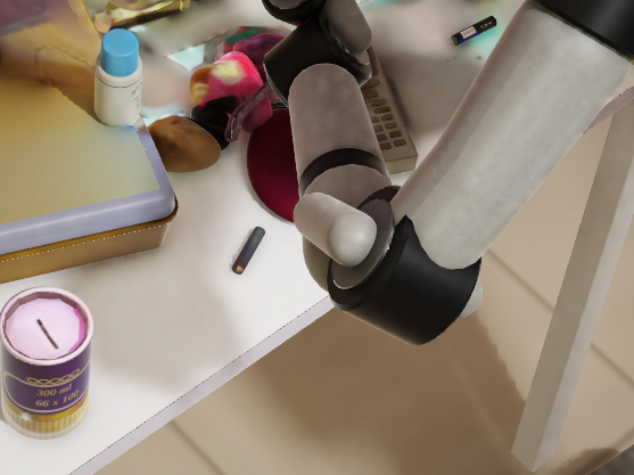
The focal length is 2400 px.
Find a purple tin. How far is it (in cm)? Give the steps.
Position in the image: (48, 417)
Opposite edges: (1, 389), (88, 390)
Size in the image = sqrt((88 - 1)^2 + (390 - 389)^2) = 87 px
Physical size ≈ 6.4 cm
Distance from the camera = focal length * physical size / size in the image = 2400 * 6.4 / 87 = 176.6 cm
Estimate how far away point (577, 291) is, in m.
2.411
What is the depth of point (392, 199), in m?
1.524
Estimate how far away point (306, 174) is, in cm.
164.4
